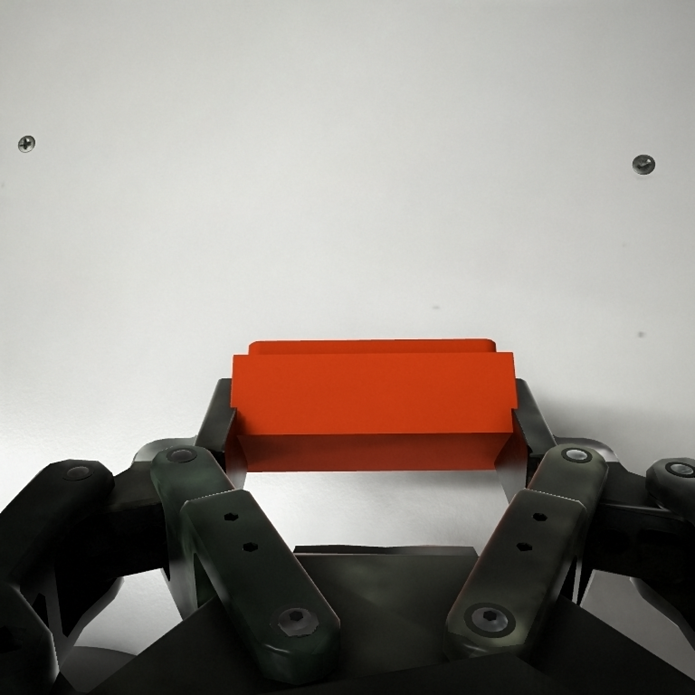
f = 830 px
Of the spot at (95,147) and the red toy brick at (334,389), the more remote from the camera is the spot at (95,147).
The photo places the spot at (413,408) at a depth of 18.3 cm.
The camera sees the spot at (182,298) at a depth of 28.8 cm.
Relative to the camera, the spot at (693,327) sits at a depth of 25.4 cm.
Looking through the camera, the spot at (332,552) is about 13.6 cm away.
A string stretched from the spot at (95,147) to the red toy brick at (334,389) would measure 17.6 cm.
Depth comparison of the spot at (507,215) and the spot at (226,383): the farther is the spot at (507,215).
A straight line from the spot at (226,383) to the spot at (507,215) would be 12.4 cm long.
